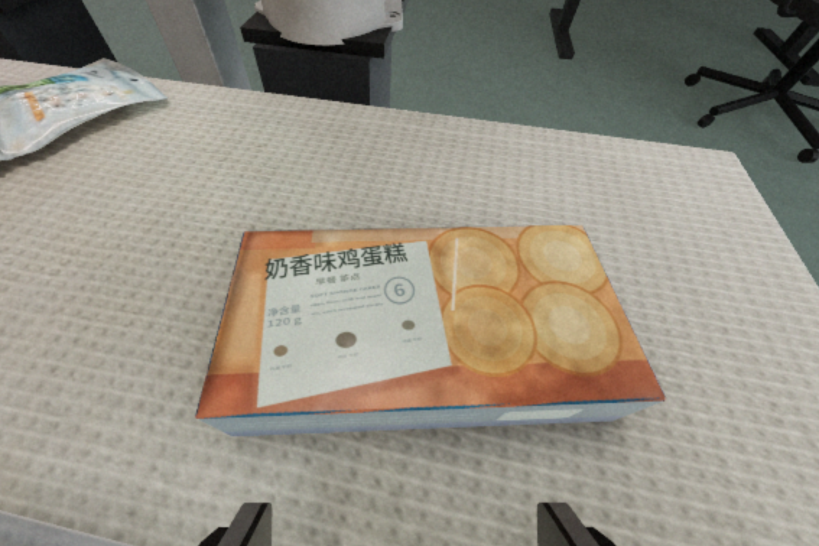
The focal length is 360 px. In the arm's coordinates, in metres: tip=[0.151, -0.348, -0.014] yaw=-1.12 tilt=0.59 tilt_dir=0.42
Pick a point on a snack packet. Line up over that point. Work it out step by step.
Snack packet: pixel (61, 100)
Going straight down, the gripper lands at: (394, 525)
Error right in the image ≈ -0.279 m
Error up in the image ≈ 0.280 m
Image right, in the arm's axes = (cos(yaw), sin(yaw)) = (cos(-1.12), sin(-1.12)) = (0.436, -0.900)
Image up, in the arm's axes = (-sin(yaw), cos(yaw)) = (0.900, 0.436)
Move = error right · image right + error up · image up = -0.279 · (0.436, -0.900) + 0.280 · (0.900, 0.436) = (0.130, 0.373) m
Target = tip + move = (0.151, -0.348) + (0.130, 0.373) = (0.281, 0.025) m
Length of the move = √(0.130² + 0.373²) = 0.395 m
Lined up before the move (within 0.02 m)? 0.395 ≥ 0.02, so no
